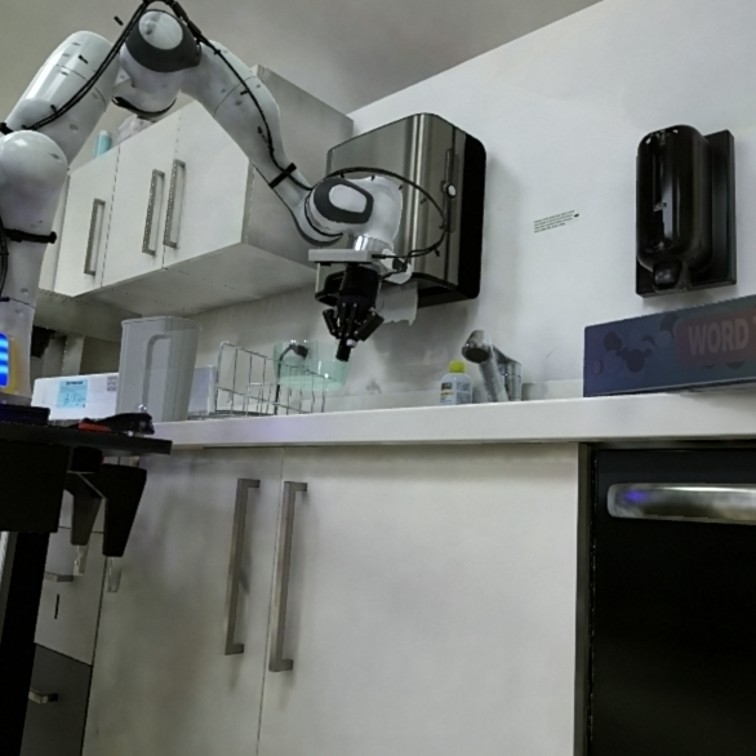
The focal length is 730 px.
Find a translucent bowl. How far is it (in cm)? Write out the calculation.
Position in the image: (328, 374)
Endpoints: (273, 366), (349, 366)
Size in pixels = 349 - 273 = 76 px
Physical size ≈ 14.0 cm
Depth = focal length * physical size / size in pixels = 730 * 14.0 / 76 = 134.5 cm
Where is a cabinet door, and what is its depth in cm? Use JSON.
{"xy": [426, 585], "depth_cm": 80.7}
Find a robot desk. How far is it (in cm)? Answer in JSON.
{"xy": [26, 485], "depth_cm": 86.3}
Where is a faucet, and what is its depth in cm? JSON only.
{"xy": [488, 368], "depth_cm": 125.4}
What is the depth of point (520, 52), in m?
1.648
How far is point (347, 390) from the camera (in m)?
1.832
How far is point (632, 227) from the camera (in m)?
1.386
